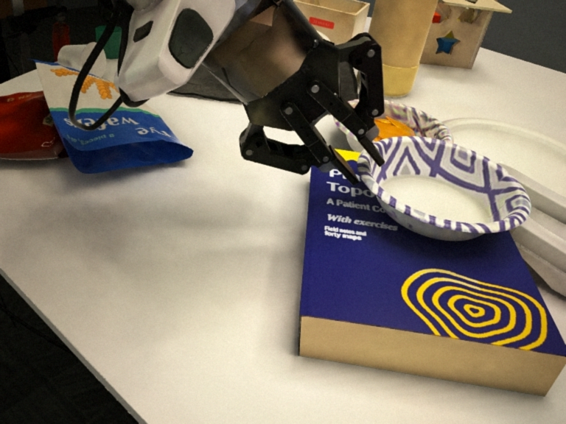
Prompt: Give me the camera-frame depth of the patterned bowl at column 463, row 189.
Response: Depth: 47.8 cm.

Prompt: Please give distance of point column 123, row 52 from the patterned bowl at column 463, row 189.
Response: About 33.6 cm, straight-line.

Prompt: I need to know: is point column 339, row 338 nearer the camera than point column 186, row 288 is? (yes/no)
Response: yes

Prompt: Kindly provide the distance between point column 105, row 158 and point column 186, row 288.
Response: Estimated: 18.9 cm.

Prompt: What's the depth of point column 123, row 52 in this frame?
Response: Close to 30.4 cm.

